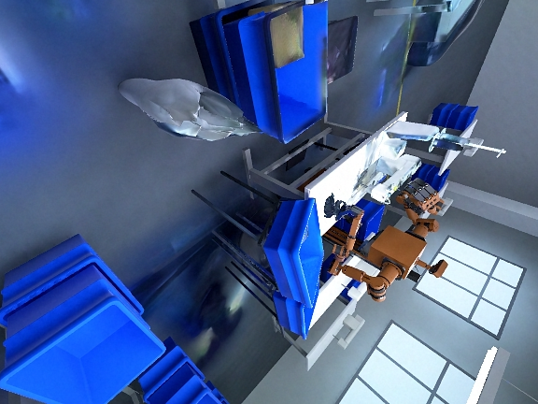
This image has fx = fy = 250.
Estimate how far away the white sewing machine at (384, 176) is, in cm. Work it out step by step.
Physical size: about 25.8 cm
Edge pixels: (370, 165), (398, 187)
Size in the image = sqrt((398 - 370)^2 + (187 - 165)^2) = 36 px
Distance = focal length * physical size / size in the image = 250 * 25.8 / 36 = 179.2 cm
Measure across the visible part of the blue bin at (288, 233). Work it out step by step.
Physical size: about 60.8 cm
Edge pixels: (286, 201), (301, 302)
Size in the image = sqrt((301 - 286)^2 + (302 - 201)^2) = 102 px
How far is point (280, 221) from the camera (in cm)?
135.2
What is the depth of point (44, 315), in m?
0.977
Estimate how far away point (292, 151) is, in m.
2.152
